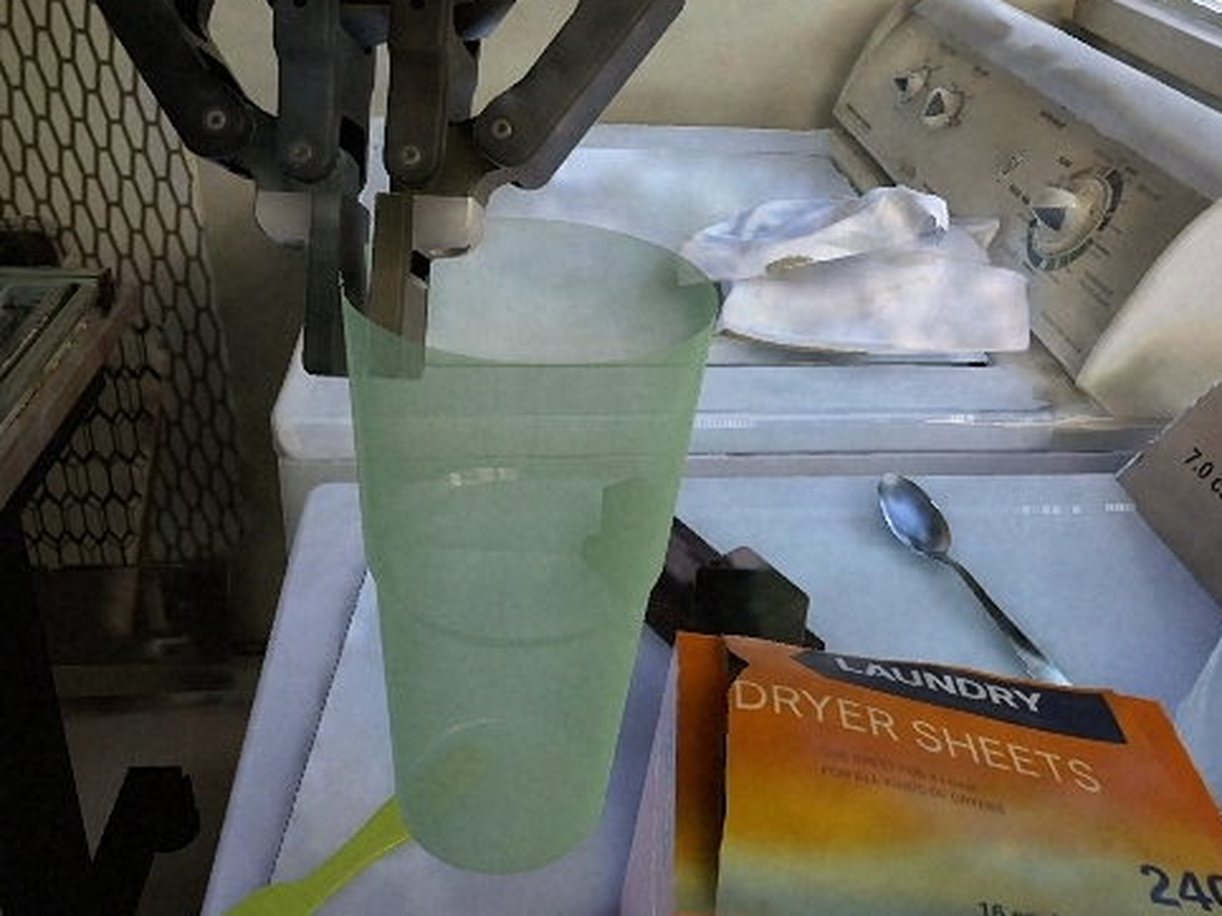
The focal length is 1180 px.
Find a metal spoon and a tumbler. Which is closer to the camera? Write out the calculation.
Metal spoon: pixel (914, 530), depth ≈ 68.9 cm
Tumbler: pixel (489, 522), depth ≈ 22.9 cm
Compare the depths: 22.9 < 68.9
Answer: tumbler
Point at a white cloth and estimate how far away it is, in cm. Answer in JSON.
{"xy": [777, 251], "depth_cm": 90.0}
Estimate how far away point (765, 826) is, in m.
0.32
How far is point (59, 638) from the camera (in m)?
1.64
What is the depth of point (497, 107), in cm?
23.8
